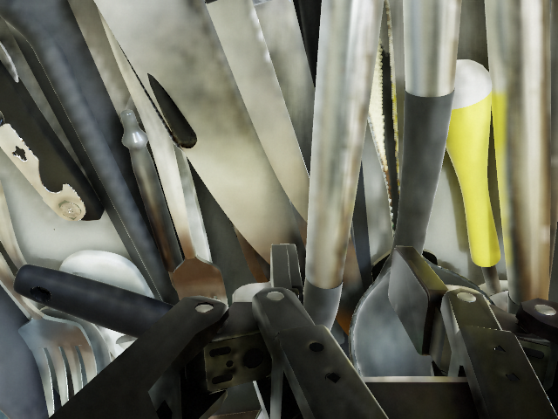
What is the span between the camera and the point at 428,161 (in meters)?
0.188

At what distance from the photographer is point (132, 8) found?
167 millimetres

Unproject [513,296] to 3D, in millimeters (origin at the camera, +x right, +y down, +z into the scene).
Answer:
(115, 43, 226)

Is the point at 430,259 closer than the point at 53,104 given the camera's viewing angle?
No

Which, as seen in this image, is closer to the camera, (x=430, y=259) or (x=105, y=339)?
(x=430, y=259)

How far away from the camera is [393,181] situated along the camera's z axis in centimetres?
23.0

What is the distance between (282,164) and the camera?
0.198 meters

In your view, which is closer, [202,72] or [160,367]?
[160,367]

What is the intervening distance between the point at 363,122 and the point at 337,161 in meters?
0.017

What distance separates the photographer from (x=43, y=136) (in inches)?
8.02

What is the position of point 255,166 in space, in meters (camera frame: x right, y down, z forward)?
(-0.011, -0.019, 0.206)

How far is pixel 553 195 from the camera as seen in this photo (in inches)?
8.21

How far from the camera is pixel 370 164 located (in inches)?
8.99

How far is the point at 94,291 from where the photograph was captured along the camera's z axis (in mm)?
251

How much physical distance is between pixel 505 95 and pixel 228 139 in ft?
0.369

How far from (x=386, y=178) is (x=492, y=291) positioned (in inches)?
3.64

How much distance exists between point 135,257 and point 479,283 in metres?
0.207
